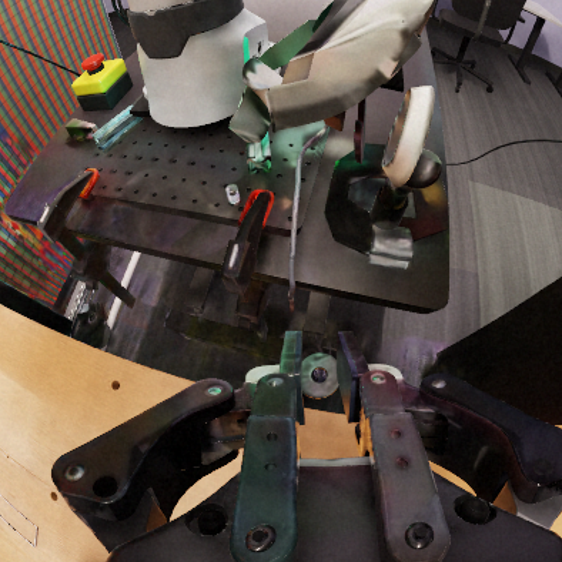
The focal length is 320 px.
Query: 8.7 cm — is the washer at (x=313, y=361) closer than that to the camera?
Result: no
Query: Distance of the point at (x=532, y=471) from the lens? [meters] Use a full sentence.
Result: The distance from the camera to the point at (x=532, y=471) is 0.046 m.
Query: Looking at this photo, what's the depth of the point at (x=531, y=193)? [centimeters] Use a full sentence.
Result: In camera coordinates, the point at (x=531, y=193) has a depth of 137.0 cm.
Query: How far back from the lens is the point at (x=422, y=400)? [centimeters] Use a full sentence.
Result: In camera coordinates, the point at (x=422, y=400) has a depth of 8.5 cm.
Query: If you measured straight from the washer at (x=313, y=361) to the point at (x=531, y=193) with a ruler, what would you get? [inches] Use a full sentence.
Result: A string stretched from the washer at (x=313, y=361) to the point at (x=531, y=193) would measure 75.8 in.
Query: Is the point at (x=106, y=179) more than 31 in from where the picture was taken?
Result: no
